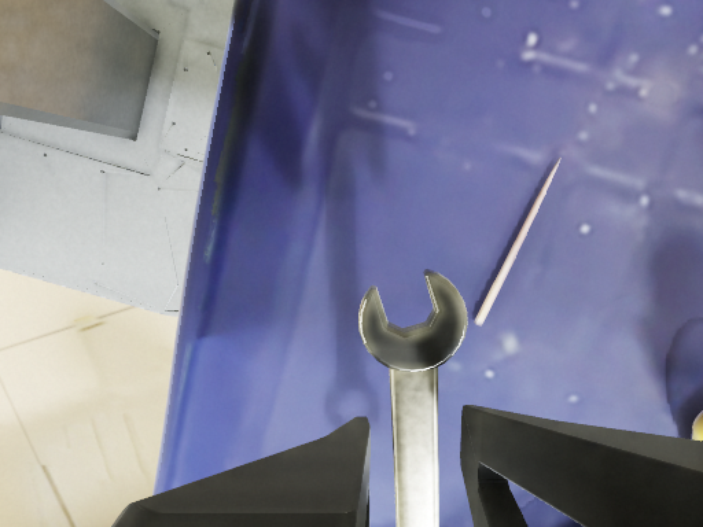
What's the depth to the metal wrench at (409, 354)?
Around 101 mm.
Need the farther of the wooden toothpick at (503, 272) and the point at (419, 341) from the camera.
The wooden toothpick at (503, 272).
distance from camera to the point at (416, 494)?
Around 108 mm.
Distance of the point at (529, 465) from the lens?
Around 70 mm.
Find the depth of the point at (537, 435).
Around 68 mm.
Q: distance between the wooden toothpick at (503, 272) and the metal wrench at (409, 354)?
Around 64 mm.
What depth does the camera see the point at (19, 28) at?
Around 333 mm.
